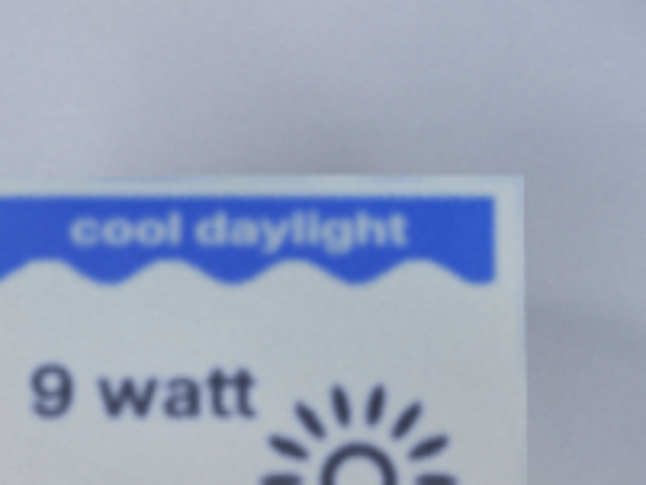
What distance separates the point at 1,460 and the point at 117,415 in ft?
0.041

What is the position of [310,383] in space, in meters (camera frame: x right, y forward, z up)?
(-0.001, 0.190, -0.014)

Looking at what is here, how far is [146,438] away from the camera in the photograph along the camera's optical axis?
0.189 m

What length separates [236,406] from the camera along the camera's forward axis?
0.621ft

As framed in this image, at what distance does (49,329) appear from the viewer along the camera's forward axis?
7.48 inches

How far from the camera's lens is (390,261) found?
19.1cm

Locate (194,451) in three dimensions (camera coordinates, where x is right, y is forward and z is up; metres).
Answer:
(-0.013, 0.189, -0.021)

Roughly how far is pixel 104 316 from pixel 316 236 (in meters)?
0.023

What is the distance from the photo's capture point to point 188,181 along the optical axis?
0.630 ft

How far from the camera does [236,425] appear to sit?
189 millimetres

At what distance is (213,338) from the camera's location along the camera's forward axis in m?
0.190

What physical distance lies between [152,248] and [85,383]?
0.60 inches

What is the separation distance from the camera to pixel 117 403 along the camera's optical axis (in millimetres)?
189

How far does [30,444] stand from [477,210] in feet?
0.167

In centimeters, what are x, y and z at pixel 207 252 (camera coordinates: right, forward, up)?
(-1.2, 19.1, -0.1)

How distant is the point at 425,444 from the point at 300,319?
0.058 feet

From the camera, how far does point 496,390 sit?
190mm
